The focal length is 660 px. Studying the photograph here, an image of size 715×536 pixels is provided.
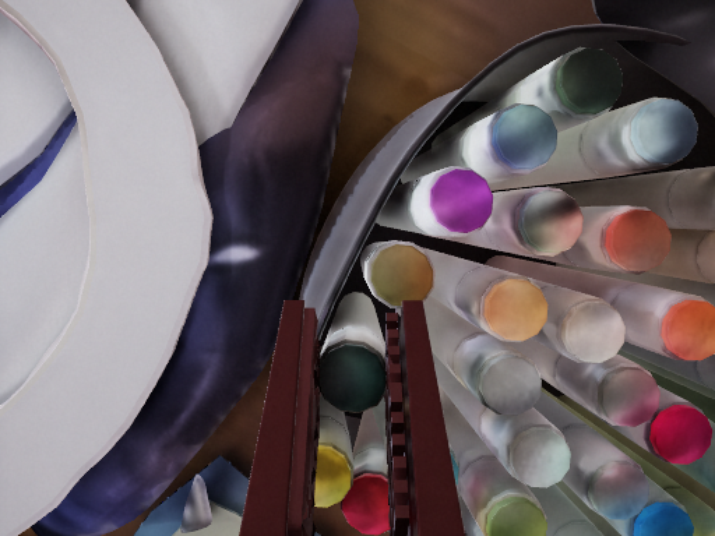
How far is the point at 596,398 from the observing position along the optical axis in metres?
0.146

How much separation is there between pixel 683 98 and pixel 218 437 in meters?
0.218

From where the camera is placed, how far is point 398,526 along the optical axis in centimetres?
9.7

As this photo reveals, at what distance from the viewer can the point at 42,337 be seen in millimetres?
224

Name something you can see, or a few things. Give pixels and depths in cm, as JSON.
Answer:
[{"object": "marker", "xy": [358, 371], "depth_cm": 12.7}, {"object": "white ring", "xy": [45, 447], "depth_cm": 22.2}]

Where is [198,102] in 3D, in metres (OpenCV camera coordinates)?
(-0.052, -0.054, 0.216)

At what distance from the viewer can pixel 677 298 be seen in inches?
5.69

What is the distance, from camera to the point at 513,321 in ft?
0.456

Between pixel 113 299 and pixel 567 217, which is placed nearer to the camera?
pixel 567 217

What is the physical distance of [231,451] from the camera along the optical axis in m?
0.286

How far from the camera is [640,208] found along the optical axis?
141 mm

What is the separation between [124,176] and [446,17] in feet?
0.490

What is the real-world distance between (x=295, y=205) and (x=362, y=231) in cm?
7.0

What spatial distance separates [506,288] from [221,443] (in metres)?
0.186

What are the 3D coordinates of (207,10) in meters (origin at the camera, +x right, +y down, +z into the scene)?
(-0.048, -0.083, 0.213)

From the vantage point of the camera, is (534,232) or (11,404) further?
(11,404)

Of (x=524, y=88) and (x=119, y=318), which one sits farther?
(x=119, y=318)

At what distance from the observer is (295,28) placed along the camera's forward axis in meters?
0.222
